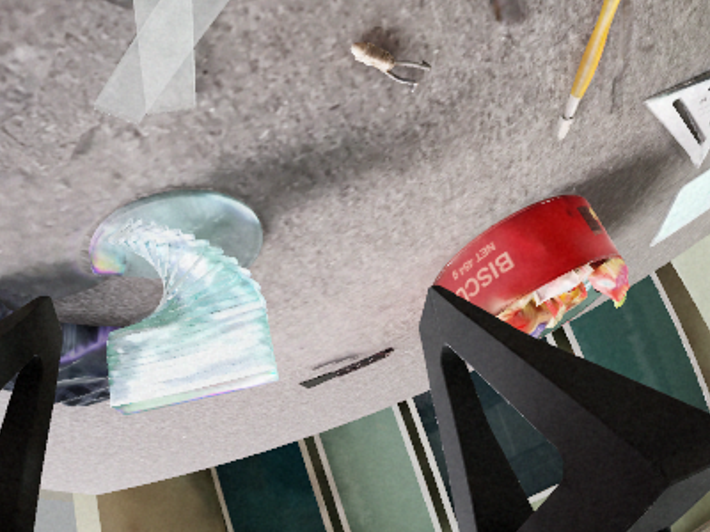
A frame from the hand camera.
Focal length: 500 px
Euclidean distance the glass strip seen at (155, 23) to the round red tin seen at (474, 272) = 42.1 centimetres.
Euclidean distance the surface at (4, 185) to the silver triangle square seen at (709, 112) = 72.9 centimetres.
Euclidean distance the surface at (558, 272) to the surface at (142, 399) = 40.4 centimetres.
